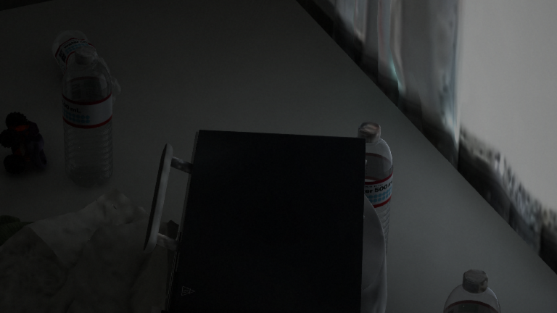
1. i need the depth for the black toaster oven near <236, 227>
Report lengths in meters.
It's roughly 2.28 m from the lens.
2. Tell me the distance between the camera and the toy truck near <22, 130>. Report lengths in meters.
Its depth is about 2.70 m.
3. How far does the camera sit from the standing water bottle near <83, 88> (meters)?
Maybe 2.61 m.
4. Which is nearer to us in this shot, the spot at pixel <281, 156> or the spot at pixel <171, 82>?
The spot at pixel <281, 156> sits closer.
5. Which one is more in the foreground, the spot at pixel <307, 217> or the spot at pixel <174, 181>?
The spot at pixel <307, 217>.
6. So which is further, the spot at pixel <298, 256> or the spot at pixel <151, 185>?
The spot at pixel <151, 185> is farther.
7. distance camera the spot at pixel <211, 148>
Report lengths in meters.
The depth is 2.42 m.
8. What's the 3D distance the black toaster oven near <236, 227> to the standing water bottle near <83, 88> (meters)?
My estimate is 0.42 m.
